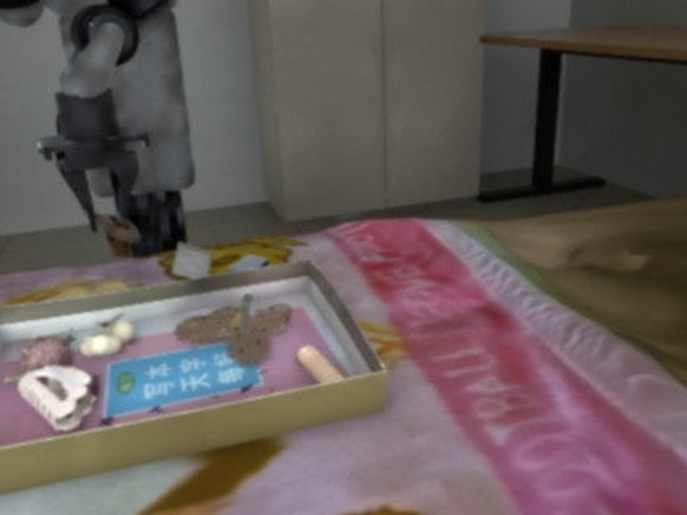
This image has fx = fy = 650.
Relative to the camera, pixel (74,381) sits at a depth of 0.500 meters.
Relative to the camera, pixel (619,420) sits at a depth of 0.474 meters.
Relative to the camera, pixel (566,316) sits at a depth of 0.608 meters.
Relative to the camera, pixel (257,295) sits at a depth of 0.683 meters.
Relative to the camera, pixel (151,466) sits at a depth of 0.450 meters.
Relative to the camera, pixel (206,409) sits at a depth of 0.445 meters.
